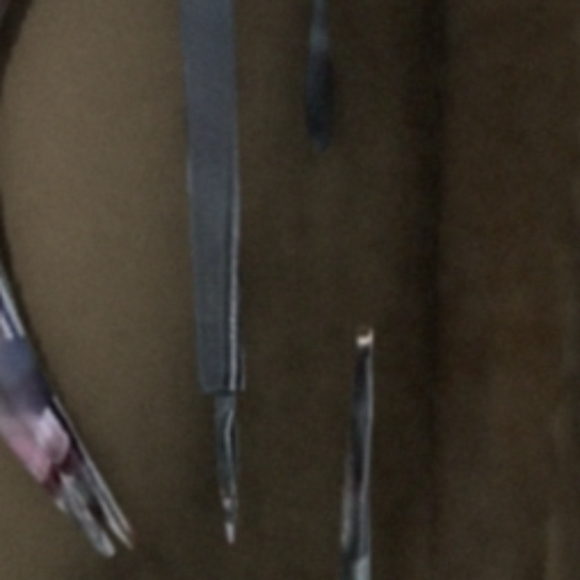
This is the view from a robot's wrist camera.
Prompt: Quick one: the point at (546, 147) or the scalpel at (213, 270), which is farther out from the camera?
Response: It's the scalpel at (213, 270).

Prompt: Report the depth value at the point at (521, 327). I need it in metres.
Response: Approximately 0.096 metres.

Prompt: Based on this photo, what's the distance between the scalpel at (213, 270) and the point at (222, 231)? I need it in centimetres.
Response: They're about 0.8 centimetres apart.

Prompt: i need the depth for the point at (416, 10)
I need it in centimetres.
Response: Maybe 12.2 centimetres.

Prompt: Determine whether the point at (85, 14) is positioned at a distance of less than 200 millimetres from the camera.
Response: Yes

